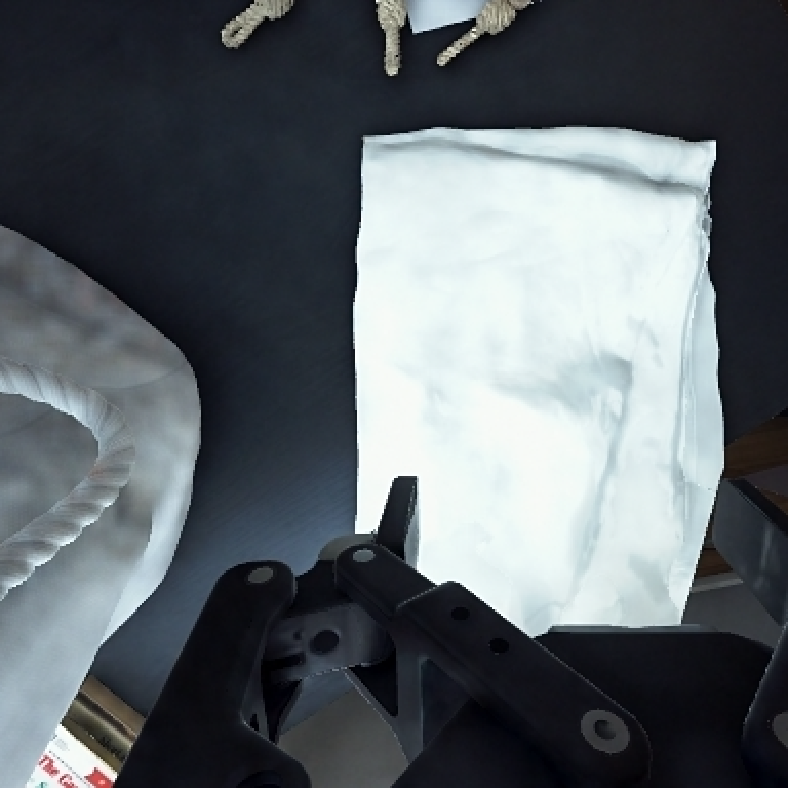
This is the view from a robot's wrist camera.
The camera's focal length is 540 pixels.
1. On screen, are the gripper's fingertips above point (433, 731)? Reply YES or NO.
YES.
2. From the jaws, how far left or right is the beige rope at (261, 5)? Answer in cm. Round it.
About 16 cm left, I think.
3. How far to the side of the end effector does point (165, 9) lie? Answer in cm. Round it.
22 cm left to line up with point (165, 9).
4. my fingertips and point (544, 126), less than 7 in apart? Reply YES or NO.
NO.
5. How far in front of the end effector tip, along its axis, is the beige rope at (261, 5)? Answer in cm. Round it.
Around 25 cm to go.
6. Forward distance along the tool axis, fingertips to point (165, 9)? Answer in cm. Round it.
Approx. 26 cm.
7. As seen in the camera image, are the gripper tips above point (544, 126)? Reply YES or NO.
NO.
